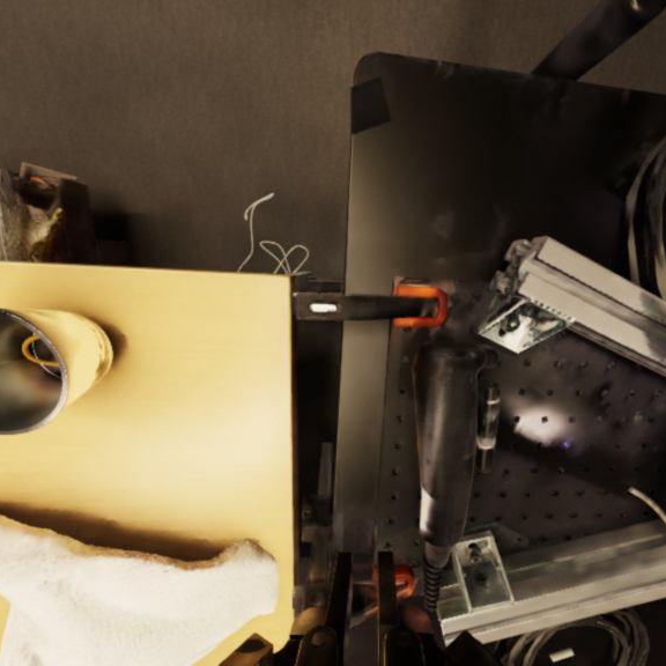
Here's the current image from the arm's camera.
Before approaching the cup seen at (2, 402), the arm must first move 0.240 meters left and 0.070 meters up.
Before approaching point (202, 631), the arm must first move 0.146 meters left and 0.144 meters down.
Before approaching point (281, 327), the arm must first move 0.069 meters left and 0.123 meters up.
Before approaching point (526, 426), the arm must first move 0.137 meters right and 0.039 meters up.
Projected onto the approach axis, the distance from the fingertips to the cup comes to 0.051 meters.
The fingertips would draw level with point (202, 631) after a forward move of 0.126 meters.
